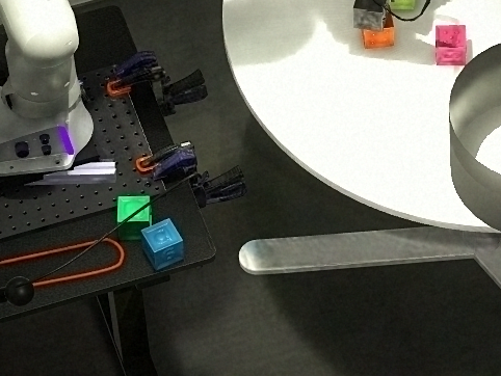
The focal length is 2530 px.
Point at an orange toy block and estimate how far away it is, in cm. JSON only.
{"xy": [372, 38], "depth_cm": 454.1}
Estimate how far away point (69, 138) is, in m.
4.27
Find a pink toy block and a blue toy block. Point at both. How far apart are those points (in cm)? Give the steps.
Pink toy block: at (448, 52), depth ≈ 450.7 cm
Blue toy block: at (159, 245), depth ≈ 419.6 cm
Gap across the image ≈ 58.8 cm
Depth gap = 450.7 - 419.6 = 31.1 cm
Straight-line distance = √(gap across the image² + depth gap²) = √(58.8² + 31.1²) = 66.5 cm
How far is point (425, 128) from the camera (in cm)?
444.4
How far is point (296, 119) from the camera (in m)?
4.45
